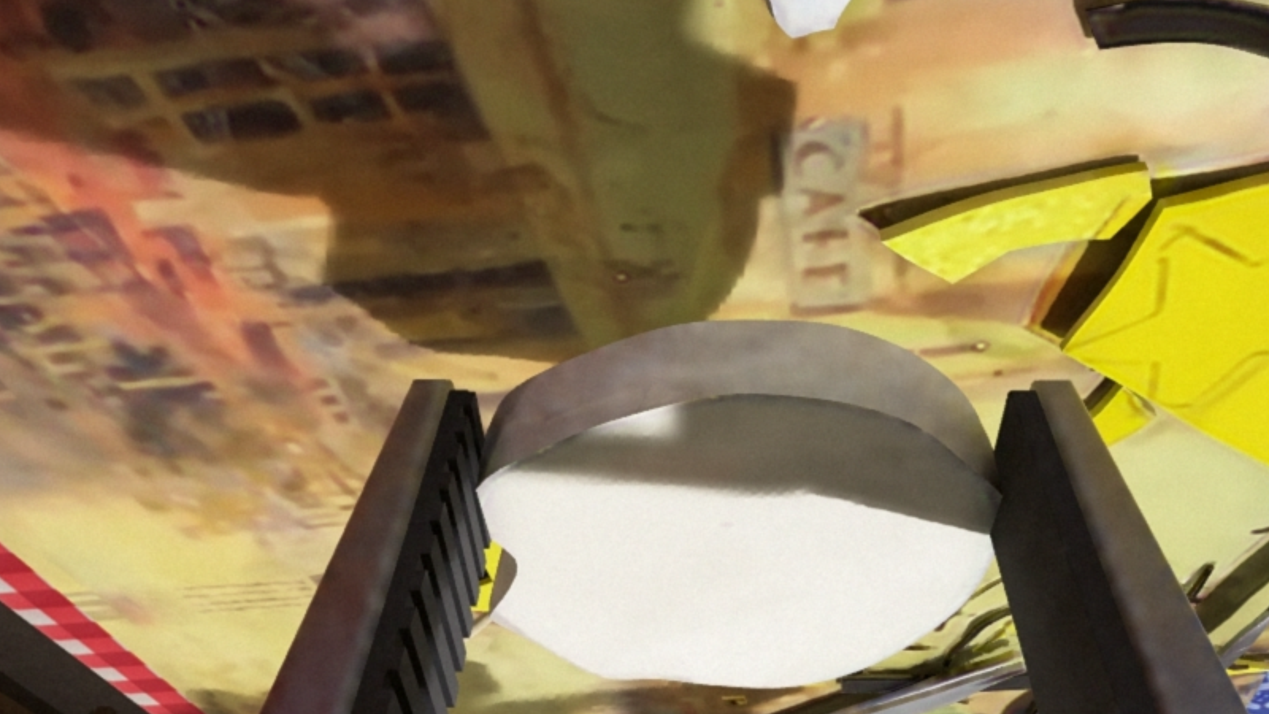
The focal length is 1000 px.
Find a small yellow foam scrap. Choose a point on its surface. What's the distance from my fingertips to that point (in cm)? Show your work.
Where the fingertips would meet: at (739, 411), depth ~ 12.7 cm
Small yellow foam scrap: at (1106, 207), depth ~ 16.1 cm
Forward = object depth - fingertip depth = 16.1 - 12.7 = 3.4 cm
Right of the fingertips ~ 6.0 cm
Down from the fingertips ~ -2.9 cm
Distance = sqrt(forward**2 + right**2 + down**2) = sqrt(3.4**2 + 6.0**2 + (-2.9)**2) = 7.5 cm
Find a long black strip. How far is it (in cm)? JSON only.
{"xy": [1228, 24], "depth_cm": 14.0}
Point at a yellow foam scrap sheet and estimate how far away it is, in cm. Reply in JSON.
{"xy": [1180, 318], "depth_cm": 17.7}
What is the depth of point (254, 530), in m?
0.238
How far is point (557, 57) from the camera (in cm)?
14.6
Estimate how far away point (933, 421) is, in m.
0.112
